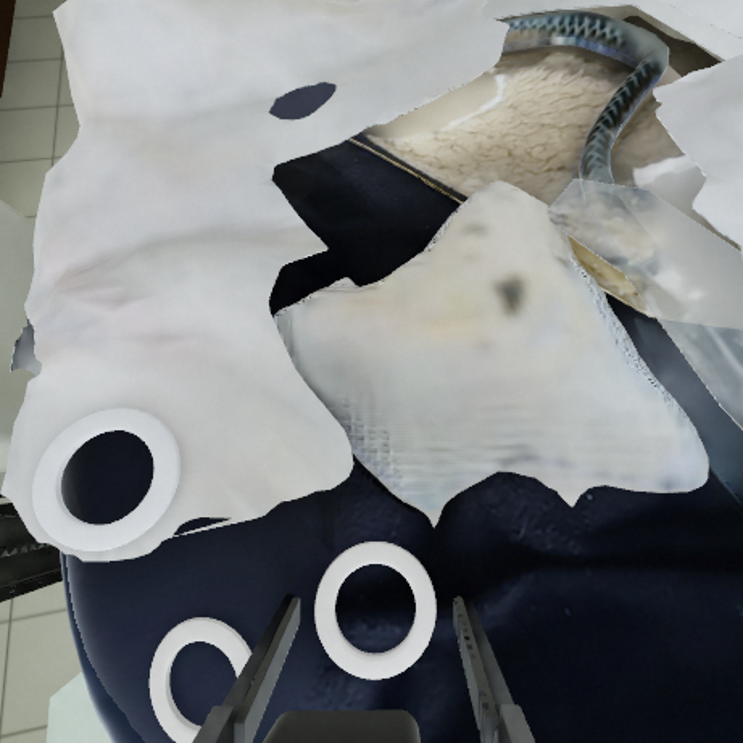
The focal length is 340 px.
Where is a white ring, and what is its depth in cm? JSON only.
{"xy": [137, 524], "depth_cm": 13.4}
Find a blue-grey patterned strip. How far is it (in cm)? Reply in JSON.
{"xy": [645, 78], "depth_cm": 19.1}
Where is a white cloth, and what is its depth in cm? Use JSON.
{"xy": [174, 55], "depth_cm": 21.0}
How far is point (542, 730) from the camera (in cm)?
14.8
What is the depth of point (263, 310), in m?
0.15
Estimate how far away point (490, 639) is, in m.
0.16
